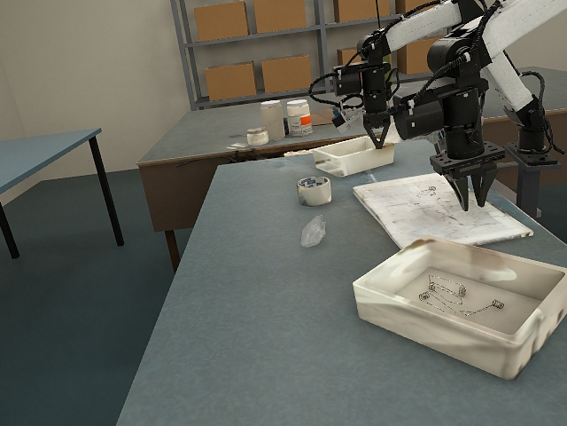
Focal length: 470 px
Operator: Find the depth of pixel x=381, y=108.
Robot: It's roughly 1.20 m from the lens.
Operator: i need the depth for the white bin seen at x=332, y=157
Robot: Approximately 1.36 m.
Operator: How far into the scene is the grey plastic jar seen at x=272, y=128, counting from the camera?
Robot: Its depth is about 1.88 m.
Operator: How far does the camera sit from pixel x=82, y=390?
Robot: About 1.78 m.
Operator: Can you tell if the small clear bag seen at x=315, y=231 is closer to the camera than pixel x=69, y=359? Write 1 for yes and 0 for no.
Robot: 1
